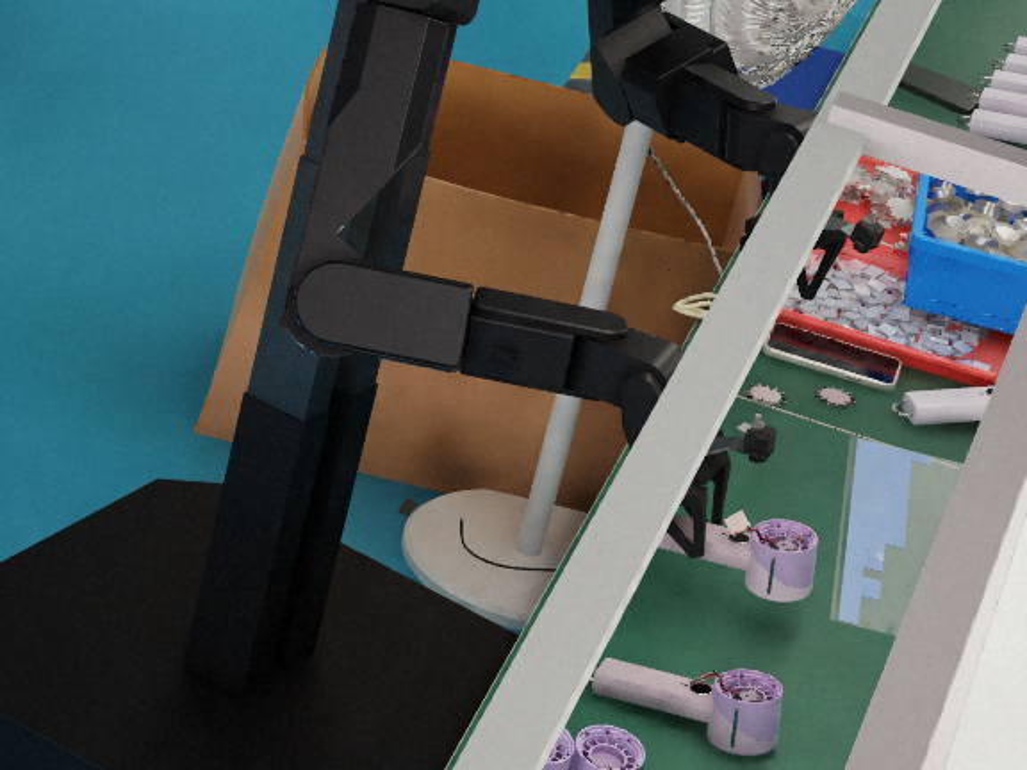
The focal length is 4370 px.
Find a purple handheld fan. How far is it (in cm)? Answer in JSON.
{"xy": [769, 548], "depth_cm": 420.8}
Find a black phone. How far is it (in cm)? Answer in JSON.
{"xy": [883, 366], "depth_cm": 483.1}
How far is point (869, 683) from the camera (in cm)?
423.6
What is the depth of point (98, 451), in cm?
567.2
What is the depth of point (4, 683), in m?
4.69
